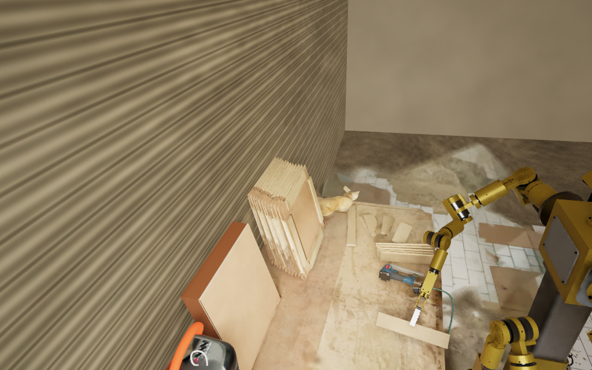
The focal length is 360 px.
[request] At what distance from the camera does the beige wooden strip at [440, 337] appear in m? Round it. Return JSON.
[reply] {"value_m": 1.5}
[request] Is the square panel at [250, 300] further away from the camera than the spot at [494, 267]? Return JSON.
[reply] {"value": false}
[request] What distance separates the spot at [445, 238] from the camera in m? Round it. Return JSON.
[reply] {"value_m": 1.6}
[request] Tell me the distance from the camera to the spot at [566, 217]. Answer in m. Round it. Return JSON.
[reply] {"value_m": 1.3}
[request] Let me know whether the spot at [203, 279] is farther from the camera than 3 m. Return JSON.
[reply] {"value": false}
